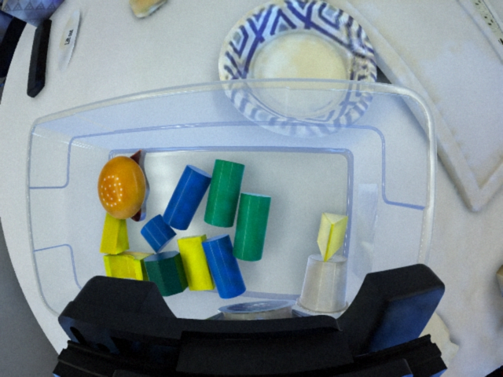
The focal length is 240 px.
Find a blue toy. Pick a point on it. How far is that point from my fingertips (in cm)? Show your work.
Where the fingertips would meet: pixel (256, 316), depth ≈ 14.6 cm
Blue toy: pixel (185, 199), depth ≈ 21.8 cm
Forward = object depth − fingertip depth = 21.8 − 14.6 = 7.2 cm
Right of the fingertips ≈ -6.5 cm
Down from the fingertips ≈ -7.5 cm
Straight-line distance = √(forward² + right² + down²) = √(7.2² + (-6.5)² + (-7.5)²) = 12.3 cm
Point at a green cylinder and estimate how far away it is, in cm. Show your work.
Location: (221, 184)
Edge pixels: (217, 226), (230, 161)
Span in the image = √((230 − 217)² + (226 − 161)²) = 66 px
Real span ≈ 5.9 cm
Depth = focal length × real span / span in the image = 240 × 5.9 / 66 = 21.5 cm
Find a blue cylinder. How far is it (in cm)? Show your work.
Location: (229, 285)
Edge pixels: (210, 271), (238, 262)
Span in the image = √((238 − 210)² + (271 − 262)²) = 29 px
Real span ≈ 2.8 cm
Depth = focal length × real span / span in the image = 240 × 2.8 / 29 = 23.2 cm
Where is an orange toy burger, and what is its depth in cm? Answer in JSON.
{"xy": [128, 198], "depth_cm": 23.0}
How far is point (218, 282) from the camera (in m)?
0.215
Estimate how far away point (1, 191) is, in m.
0.348
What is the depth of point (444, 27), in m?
0.169
